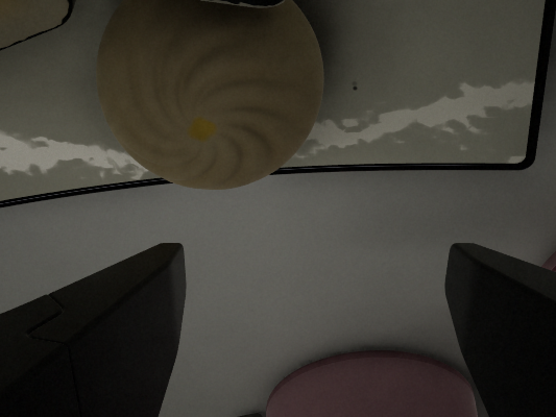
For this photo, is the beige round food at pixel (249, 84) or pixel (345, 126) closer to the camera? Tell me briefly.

The beige round food at pixel (249, 84) is closest.

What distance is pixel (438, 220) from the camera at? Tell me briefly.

About 26.4 centimeters.

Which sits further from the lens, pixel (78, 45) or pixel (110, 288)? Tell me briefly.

Pixel (78, 45), by depth.

